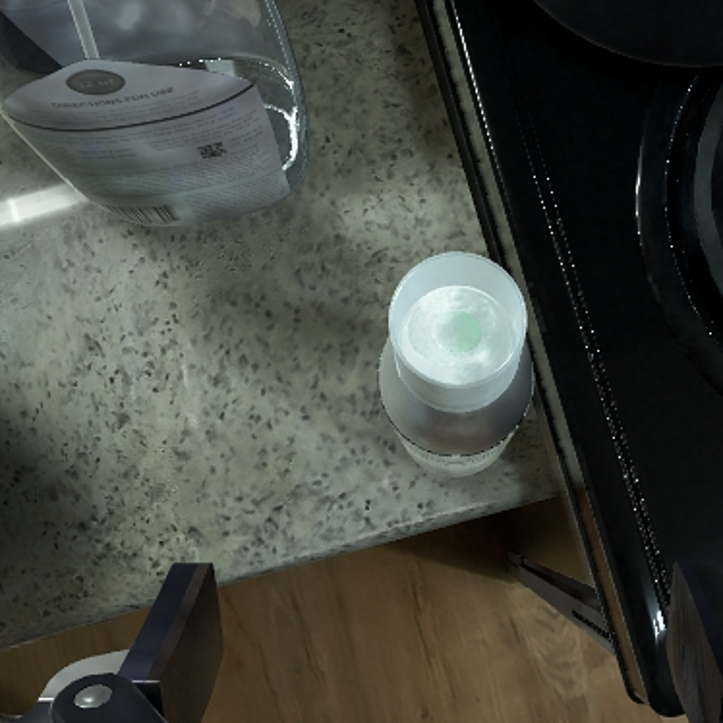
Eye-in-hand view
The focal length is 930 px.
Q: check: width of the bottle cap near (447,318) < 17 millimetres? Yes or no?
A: no
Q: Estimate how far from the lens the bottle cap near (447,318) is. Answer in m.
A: That's 0.226 metres.
